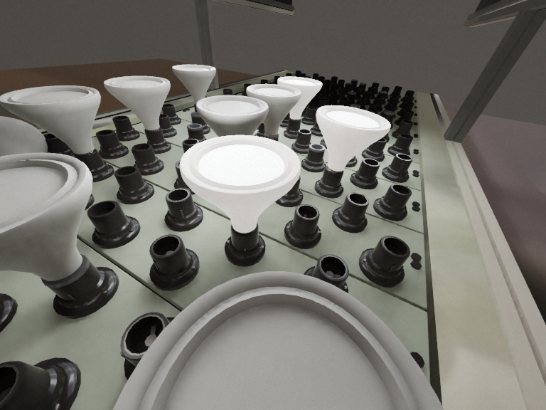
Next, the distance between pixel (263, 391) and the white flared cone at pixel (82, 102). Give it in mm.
441 millimeters.
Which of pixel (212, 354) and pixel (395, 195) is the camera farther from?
Pixel (395, 195).
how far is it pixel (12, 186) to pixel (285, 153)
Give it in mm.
234 millimeters.
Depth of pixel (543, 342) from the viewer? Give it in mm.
222 millimeters.
